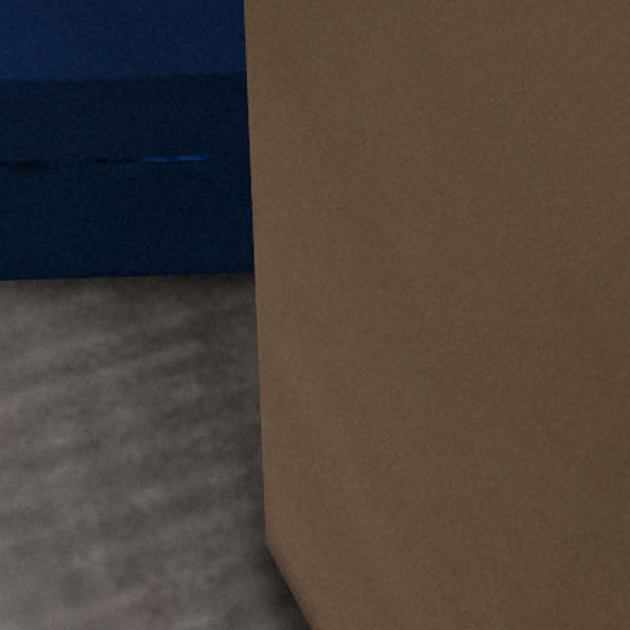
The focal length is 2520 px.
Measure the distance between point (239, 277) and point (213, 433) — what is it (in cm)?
3.1

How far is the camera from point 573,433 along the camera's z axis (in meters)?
0.242

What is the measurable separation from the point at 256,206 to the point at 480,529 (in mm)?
59

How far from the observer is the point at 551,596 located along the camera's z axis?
0.269 metres

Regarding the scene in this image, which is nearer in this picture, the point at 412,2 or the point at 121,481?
the point at 412,2

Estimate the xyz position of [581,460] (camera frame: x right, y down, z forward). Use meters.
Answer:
(0.026, 0.014, 0.244)

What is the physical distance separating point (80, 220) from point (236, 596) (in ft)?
0.225

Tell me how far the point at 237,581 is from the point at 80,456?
0.036 m

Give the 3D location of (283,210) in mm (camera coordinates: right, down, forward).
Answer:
(-4, -13, 308)

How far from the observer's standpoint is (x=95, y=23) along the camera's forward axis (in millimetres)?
394

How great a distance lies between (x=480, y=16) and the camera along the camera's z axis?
22.0cm

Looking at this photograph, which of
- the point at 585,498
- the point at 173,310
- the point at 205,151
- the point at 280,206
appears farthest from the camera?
the point at 173,310

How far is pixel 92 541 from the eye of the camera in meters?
0.417

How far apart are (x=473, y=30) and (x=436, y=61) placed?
0.039ft

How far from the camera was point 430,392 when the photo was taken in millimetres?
280

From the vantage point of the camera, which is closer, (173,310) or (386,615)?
(386,615)

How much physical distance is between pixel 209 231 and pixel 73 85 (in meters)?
0.047

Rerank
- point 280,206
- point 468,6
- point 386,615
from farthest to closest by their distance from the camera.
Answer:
point 386,615
point 280,206
point 468,6

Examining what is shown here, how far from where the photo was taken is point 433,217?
254 millimetres

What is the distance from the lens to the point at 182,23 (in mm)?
394

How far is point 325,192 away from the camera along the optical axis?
286mm

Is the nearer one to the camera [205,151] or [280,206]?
[280,206]

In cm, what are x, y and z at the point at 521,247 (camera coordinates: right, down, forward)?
(1.9, -0.6, 23.5)
